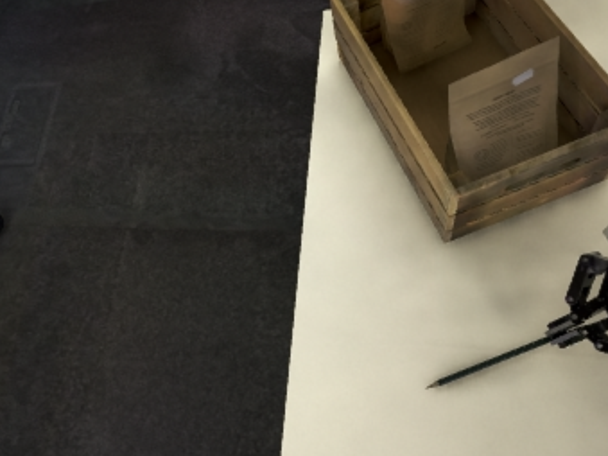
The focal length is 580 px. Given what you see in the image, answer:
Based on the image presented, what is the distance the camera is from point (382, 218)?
0.835m

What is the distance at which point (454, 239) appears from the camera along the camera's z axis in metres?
0.808

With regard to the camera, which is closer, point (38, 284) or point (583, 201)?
point (583, 201)

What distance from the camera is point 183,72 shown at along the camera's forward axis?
1933 millimetres

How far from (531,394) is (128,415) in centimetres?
111.5

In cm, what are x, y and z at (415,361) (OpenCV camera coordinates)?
(13.3, 16.6, 75.4)

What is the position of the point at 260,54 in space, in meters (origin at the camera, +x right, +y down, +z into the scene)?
(-0.151, -0.573, 1.911)

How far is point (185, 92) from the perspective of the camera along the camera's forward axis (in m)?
1.899

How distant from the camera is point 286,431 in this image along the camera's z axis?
740mm

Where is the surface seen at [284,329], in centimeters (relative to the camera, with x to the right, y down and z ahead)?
(-6.0, 26.6, 154.3)

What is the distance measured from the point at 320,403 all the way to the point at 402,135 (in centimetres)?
35.7

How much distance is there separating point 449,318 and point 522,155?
22.0 centimetres

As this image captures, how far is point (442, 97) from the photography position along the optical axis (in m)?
0.888

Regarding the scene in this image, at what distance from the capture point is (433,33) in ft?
2.829

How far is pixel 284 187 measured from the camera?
5.600 ft

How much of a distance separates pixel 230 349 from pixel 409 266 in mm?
856

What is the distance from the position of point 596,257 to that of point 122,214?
4.569 ft

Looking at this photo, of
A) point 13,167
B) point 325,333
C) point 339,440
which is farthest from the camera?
point 13,167

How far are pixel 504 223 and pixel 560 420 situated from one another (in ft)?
0.806

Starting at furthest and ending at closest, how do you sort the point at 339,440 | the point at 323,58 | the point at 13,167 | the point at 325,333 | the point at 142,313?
1. the point at 13,167
2. the point at 142,313
3. the point at 323,58
4. the point at 325,333
5. the point at 339,440

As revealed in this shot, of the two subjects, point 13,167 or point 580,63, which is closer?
point 580,63

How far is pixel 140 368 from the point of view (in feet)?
5.092
